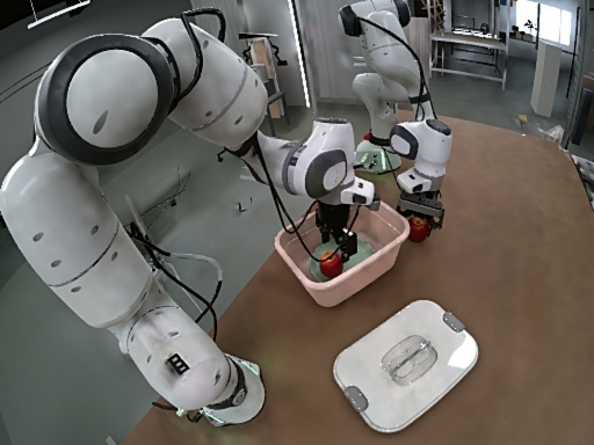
### What distance is there between the surface at (x=93, y=242) and the surface at (x=180, y=249)? Give it in centimeters. Digits only.
201.6

### What distance is there between the surface at (x=236, y=202) and the surface at (x=196, y=399)? Give it in centimeters. Digits only.
220.2

### What distance is there between the surface at (x=182, y=17) and the surface at (x=78, y=126)? Give it in centimeters. Digits only.
13.4

